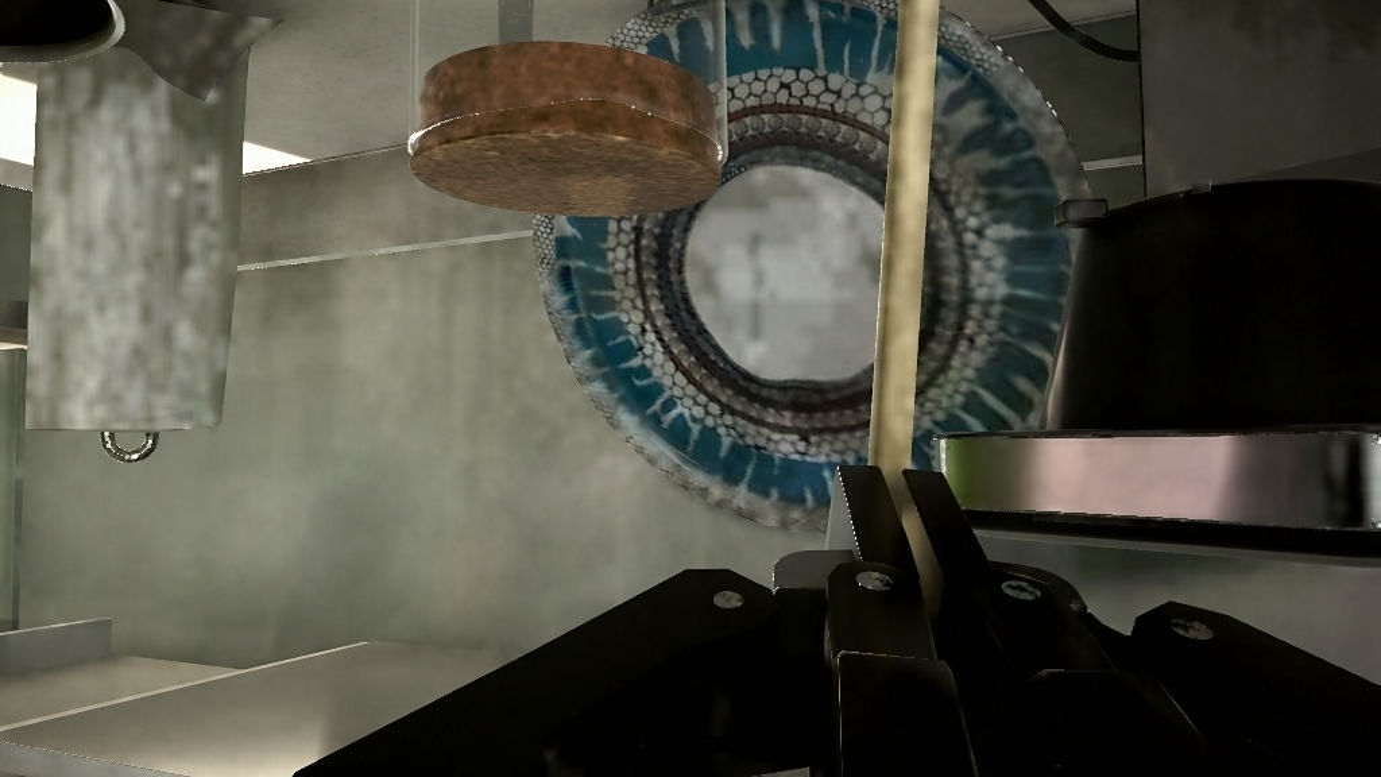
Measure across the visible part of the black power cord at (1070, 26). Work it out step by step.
Actual size ≈ 6.7 cm
Edge pixels: (1034, 7), (1134, 61)
Apparent size = √((1134 - 1034)² + (61 - 7)²) = 114 px
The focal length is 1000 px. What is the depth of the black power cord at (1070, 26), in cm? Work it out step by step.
Depth = focal length × actual size / apparent size = 1000 × 6.7 / 114 = 58.8 cm
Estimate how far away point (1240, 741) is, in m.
0.118
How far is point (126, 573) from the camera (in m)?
1.188
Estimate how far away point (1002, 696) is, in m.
0.108
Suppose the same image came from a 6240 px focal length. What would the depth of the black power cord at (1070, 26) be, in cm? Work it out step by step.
Depth = focal length × actual size / apparent size = 6240 × 6.7 / 114 = 366.7 cm
